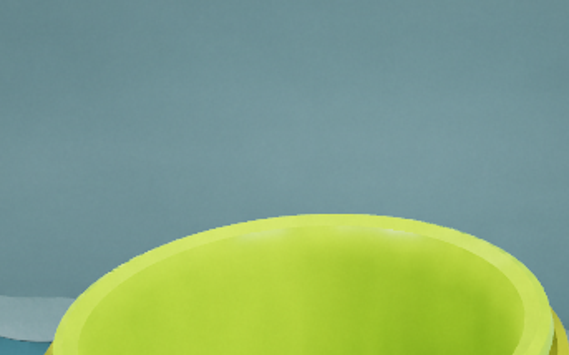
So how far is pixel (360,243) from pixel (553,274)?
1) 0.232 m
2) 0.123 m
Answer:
2
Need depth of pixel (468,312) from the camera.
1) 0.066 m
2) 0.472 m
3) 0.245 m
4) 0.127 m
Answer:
2
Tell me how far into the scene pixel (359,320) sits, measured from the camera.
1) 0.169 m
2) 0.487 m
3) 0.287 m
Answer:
2
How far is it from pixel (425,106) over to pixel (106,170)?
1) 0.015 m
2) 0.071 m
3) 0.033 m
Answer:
2
